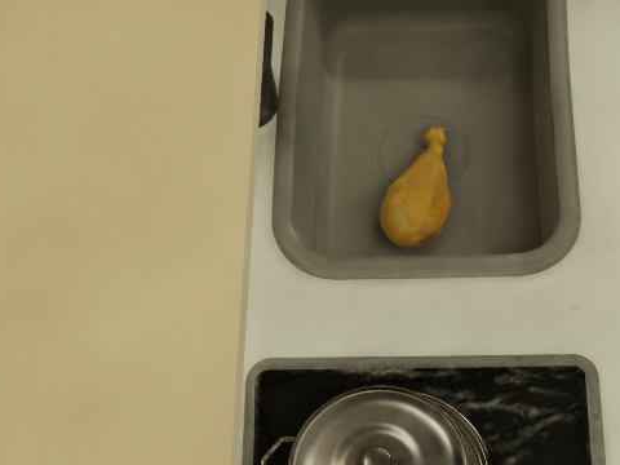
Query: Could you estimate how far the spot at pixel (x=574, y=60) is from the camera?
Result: That's 841 mm.
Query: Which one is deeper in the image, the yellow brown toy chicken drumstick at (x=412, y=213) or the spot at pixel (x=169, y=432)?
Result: The yellow brown toy chicken drumstick at (x=412, y=213) sits farther back.
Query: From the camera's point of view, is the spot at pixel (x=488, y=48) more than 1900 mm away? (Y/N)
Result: N
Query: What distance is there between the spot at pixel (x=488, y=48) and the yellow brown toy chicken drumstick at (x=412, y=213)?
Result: That's roughly 161 mm.
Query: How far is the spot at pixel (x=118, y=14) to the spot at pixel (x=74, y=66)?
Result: ~18 mm
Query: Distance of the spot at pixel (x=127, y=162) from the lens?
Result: Roughly 321 mm from the viewpoint.
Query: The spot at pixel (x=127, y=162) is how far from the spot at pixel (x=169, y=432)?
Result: Estimated: 69 mm.
